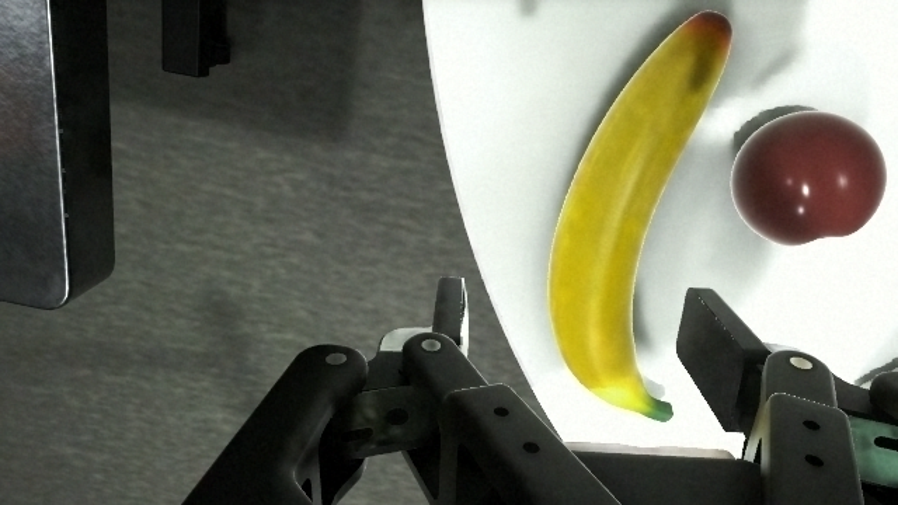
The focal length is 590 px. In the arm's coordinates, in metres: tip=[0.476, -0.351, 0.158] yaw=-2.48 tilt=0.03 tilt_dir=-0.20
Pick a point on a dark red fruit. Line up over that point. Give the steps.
Dark red fruit: pixel (829, 163)
Going straight down, the gripper lands at: (534, 205)
Gap right in the picture ≈ 0.100 m
Gap up in the picture ≈ 0.034 m
Picture right, in the arm's axes = (cos(yaw), sin(yaw)) = (cos(-2.48), sin(-2.48)) = (-0.789, -0.614)
Picture up, in the arm's axes = (-sin(yaw), cos(yaw)) = (0.614, -0.789)
Move = gap right * picture right + gap up * picture up = 0.100 * (-0.789, -0.614) + 0.034 * (0.614, -0.789) = (-0.058, -0.088) m
New position = tip + move = (0.476, -0.351) + (-0.058, -0.088) = (0.418, -0.439) m
Distance to move = sqrt((-0.058)^2 + (-0.088)^2) = 0.105 m
Lined up before moving (within 0.02 m)? 0.105 >= 0.02, so no
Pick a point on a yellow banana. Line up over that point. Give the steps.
Yellow banana: pixel (651, 114)
Going straight down, the gripper lands at: (534, 205)
Gap right in the picture ≈ 0.038 m
Gap up in the picture ≈ 0.047 m
Picture right, in the arm's axes = (cos(yaw), sin(yaw)) = (cos(-2.48), sin(-2.48)) = (-0.789, -0.614)
Picture up, in the arm's axes = (-sin(yaw), cos(yaw)) = (0.614, -0.789)
Move = gap right * picture right + gap up * picture up = 0.038 * (-0.789, -0.614) + 0.047 * (0.614, -0.789) = (-0.001, -0.060) m
New position = tip + move = (0.476, -0.351) + (-0.001, -0.060) = (0.475, -0.411) m
Distance to move = sqrt((-0.001)^2 + (-0.060)^2) = 0.060 m
Lined up before moving (within 0.02 m)? 0.060 >= 0.02, so no
